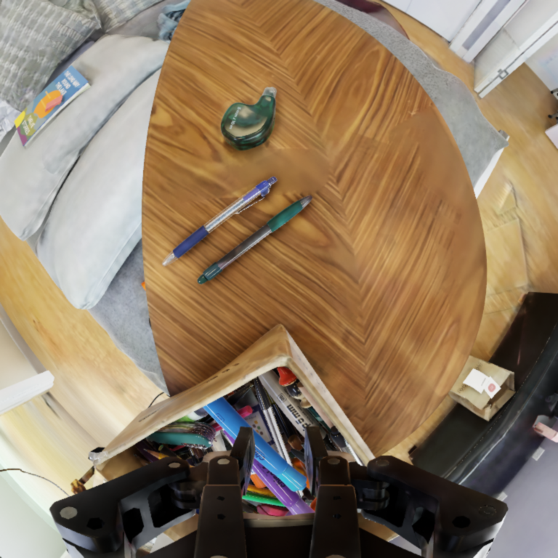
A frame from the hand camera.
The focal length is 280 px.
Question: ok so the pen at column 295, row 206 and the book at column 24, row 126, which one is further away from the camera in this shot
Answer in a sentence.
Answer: The book, it's more distant.

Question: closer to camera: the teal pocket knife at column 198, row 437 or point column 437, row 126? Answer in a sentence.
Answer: The closer one is the teal pocket knife at column 198, row 437.

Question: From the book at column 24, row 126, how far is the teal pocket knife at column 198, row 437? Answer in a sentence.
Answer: The distance is about 0.873 m.

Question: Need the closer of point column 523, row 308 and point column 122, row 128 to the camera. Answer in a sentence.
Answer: Point column 122, row 128 sits closer.

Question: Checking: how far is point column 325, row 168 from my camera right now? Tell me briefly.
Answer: 0.268 m from the camera.

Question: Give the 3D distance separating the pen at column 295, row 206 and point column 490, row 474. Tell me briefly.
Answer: roughly 1.488 m

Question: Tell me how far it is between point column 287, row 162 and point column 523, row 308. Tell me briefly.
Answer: Estimated: 1.652 m.

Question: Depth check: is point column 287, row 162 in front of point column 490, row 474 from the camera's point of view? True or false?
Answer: true

